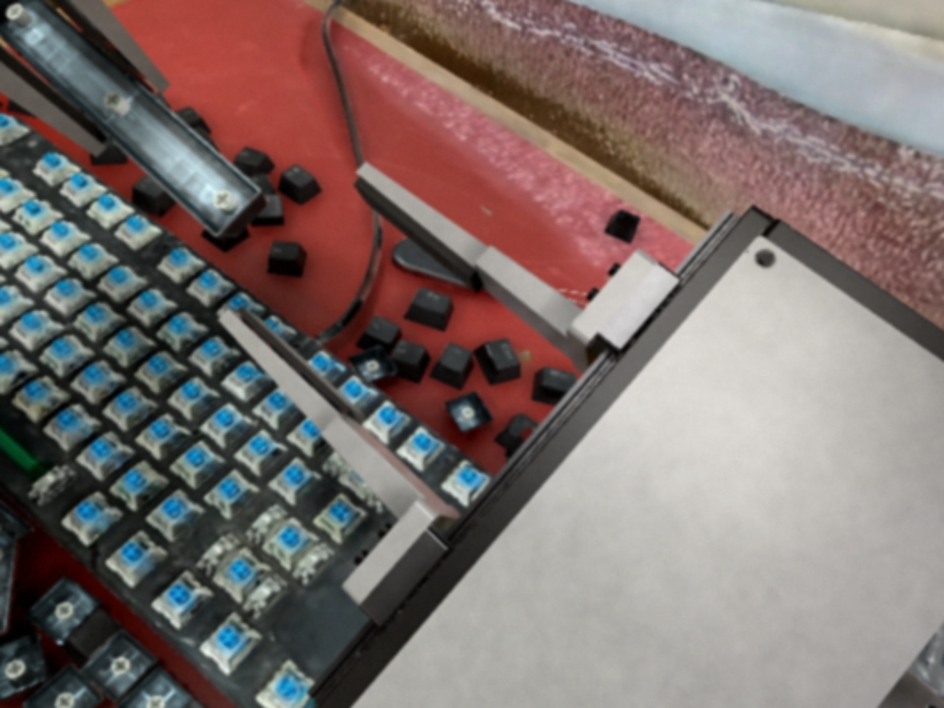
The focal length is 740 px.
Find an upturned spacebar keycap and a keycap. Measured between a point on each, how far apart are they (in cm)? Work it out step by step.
Upturned spacebar keycap: pixel (110, 110), depth ~ 22.2 cm
Keycap: pixel (297, 182), depth ~ 40.8 cm
Difference in the image plane ~ 2.4 cm
Depth difference = 40.8 - 22.2 = 18.6 cm
Straight-line distance = sqrt(difference in the image plane**2 + depth difference**2) = sqrt(2.4**2 + 18.6**2) = 18.8 cm
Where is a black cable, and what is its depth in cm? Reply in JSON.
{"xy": [332, 11], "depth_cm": 49.4}
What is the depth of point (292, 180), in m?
0.407
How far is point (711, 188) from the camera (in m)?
0.478
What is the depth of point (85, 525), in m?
0.270
